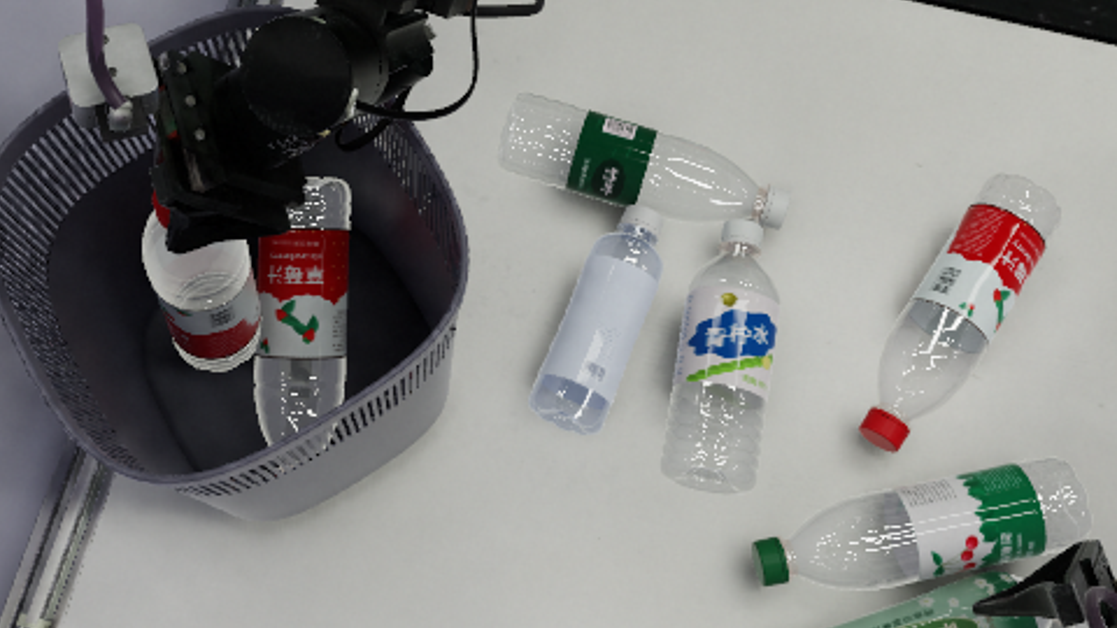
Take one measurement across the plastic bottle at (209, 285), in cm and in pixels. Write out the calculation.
Actual size ≈ 6.0 cm
Endpoints: (158, 296), (253, 277)
Apparent size = sqrt((253 - 158)^2 + (296 - 277)^2) = 97 px
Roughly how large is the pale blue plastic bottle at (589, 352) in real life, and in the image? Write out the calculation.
Actual size ≈ 16.3 cm
Endpoints: (559, 427), (642, 221)
Apparent size = sqrt((642 - 559)^2 + (427 - 221)^2) = 222 px
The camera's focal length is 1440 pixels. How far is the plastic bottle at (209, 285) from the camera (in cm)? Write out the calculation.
Distance = focal length * actual size / apparent size = 1440 * 6.0 / 97 = 89.1 cm
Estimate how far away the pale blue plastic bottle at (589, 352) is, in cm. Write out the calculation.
Distance = focal length * actual size / apparent size = 1440 * 16.3 / 222 = 105.7 cm
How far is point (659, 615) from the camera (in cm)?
100.3
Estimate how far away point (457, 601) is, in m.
1.008
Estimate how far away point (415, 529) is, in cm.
102.7
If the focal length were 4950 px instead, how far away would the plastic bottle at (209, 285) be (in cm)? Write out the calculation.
Distance = focal length * actual size / apparent size = 4950 * 6.0 / 97 = 306.2 cm
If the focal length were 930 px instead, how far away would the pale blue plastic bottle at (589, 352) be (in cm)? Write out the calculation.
Distance = focal length * actual size / apparent size = 930 * 16.3 / 222 = 68.3 cm
